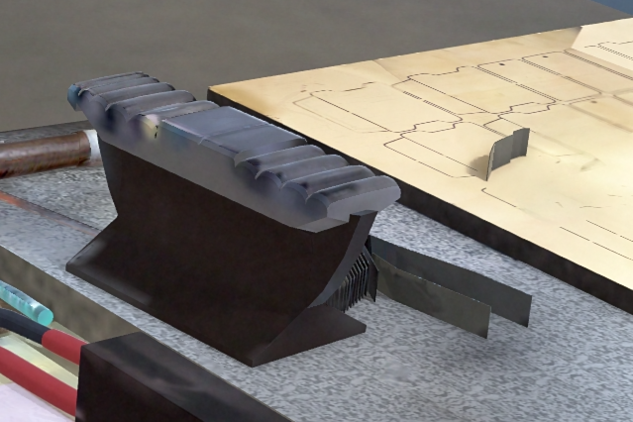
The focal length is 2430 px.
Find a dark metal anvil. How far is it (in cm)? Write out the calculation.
Pixel: (201, 181)
Edges: (168, 324), (256, 118)
Size in the image = sqrt((256 - 168)^2 + (324 - 118)^2) = 224 px
Actual size ≈ 15.1 cm
Depth = focal length * actual size / size in the image = 2430 * 15.1 / 224 = 163.8 cm
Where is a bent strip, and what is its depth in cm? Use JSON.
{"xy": [448, 301], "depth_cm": 166.1}
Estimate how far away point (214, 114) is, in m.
1.65
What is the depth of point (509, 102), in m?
2.09
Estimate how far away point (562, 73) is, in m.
2.18
